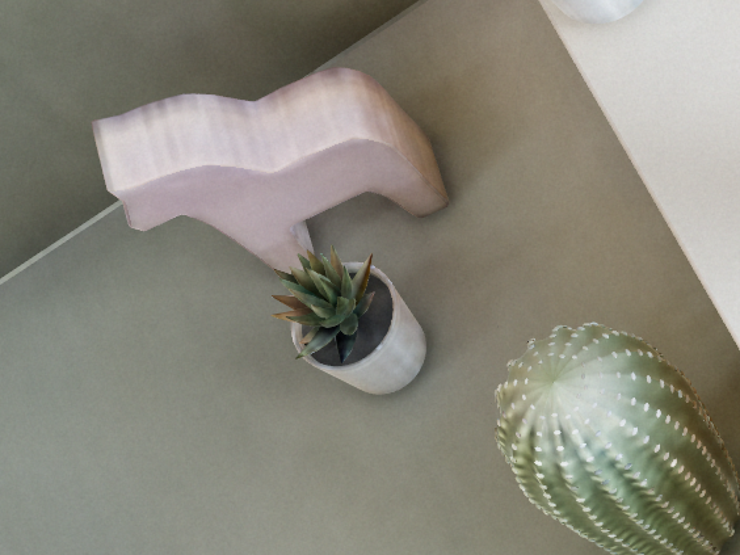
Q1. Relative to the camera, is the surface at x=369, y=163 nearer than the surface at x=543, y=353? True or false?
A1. False.

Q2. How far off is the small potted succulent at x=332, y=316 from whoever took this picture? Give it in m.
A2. 1.32 meters.

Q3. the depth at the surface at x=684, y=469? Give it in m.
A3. 1.17 meters.

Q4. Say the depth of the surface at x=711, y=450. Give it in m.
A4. 1.22 meters.

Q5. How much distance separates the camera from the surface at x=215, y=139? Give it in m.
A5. 1.33 meters.

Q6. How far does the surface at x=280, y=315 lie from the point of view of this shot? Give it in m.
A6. 1.33 meters.

